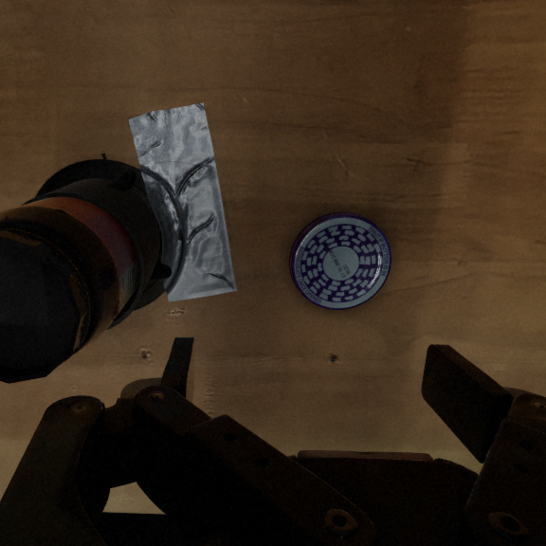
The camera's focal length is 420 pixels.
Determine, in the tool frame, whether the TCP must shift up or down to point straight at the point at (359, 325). In the gripper's own frame, the vertical direction toward the point at (359, 325) is down.
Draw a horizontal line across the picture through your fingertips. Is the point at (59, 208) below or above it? In the picture, the point at (59, 208) is above the fingertips.
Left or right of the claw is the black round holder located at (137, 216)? Should be left.
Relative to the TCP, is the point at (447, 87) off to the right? yes
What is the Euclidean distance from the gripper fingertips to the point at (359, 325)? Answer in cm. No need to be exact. It's 15 centimeters.
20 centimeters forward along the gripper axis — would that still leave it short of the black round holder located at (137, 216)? no
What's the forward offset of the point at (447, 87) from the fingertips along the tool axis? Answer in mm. 121 millimeters in the pointing direction.
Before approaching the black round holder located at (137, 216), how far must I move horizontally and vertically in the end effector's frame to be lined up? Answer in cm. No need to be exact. Move 8 centimeters to the left and 4 centimeters up.
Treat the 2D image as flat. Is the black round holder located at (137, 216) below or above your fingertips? In the 2D image, the black round holder located at (137, 216) is above the fingertips.
